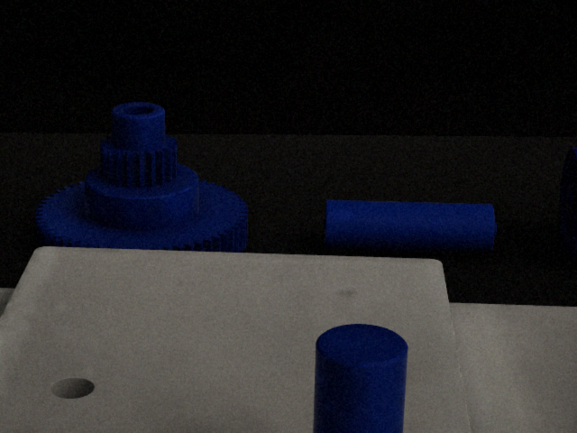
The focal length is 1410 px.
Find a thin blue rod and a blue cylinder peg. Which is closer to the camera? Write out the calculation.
Thin blue rod: at (407, 225), depth ≈ 41.1 cm
Blue cylinder peg: at (352, 363), depth ≈ 23.5 cm
Comparison: 23.5 < 41.1
Closer to the camera: blue cylinder peg
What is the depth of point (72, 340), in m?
0.32
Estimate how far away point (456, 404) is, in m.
0.29
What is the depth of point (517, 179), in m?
0.48
